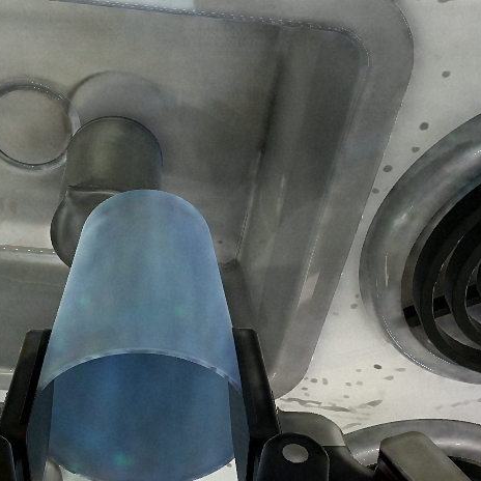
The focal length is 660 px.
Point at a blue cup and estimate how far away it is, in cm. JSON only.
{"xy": [112, 416], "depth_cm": 17.0}
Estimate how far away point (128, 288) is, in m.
0.145
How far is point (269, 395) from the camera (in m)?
0.134
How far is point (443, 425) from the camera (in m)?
0.303
